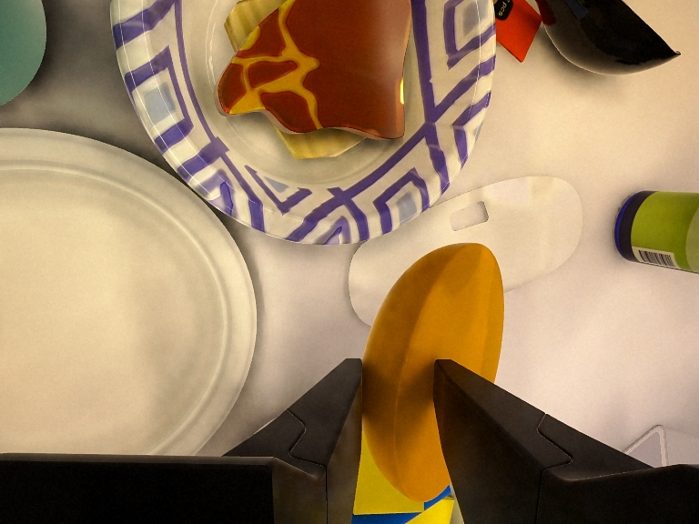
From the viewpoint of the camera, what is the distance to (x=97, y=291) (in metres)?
0.17

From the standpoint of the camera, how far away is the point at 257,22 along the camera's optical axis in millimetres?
172

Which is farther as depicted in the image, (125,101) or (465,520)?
(125,101)

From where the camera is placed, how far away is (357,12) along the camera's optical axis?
0.566 ft

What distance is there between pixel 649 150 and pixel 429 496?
0.30 meters

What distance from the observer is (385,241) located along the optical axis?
0.733 feet

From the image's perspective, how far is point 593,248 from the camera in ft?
0.96

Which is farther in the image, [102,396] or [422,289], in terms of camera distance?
[102,396]

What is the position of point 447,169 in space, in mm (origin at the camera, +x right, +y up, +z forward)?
(43, 41, 188)

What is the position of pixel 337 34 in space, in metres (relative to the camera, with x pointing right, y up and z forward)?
(-0.005, 0.091, 0.171)

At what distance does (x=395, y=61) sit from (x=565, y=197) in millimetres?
151

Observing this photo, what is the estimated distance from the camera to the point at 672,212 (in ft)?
0.86

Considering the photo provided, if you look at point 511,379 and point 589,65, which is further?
point 511,379

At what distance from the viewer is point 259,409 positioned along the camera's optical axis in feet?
0.71

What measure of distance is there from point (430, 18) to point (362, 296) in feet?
0.44

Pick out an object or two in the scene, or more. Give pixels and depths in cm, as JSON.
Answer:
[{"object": "toy steak", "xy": [362, 51], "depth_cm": 17.7}]

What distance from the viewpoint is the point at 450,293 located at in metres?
0.11

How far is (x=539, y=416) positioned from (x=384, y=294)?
0.523 feet
